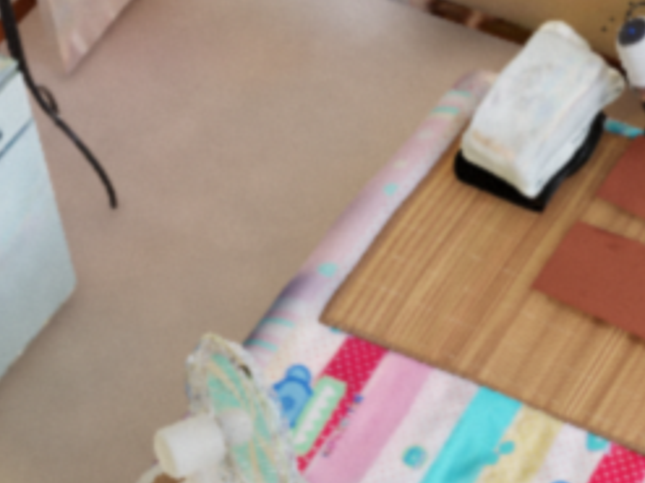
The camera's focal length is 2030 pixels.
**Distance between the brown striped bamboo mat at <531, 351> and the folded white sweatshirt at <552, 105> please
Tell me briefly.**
It comes to 0.54 metres.

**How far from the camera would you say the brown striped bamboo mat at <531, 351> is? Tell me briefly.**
Roughly 4.11 metres from the viewpoint.

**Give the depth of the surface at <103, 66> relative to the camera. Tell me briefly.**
Depth: 5.52 metres.

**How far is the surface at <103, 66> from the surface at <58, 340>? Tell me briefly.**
Close to 0.94 metres.

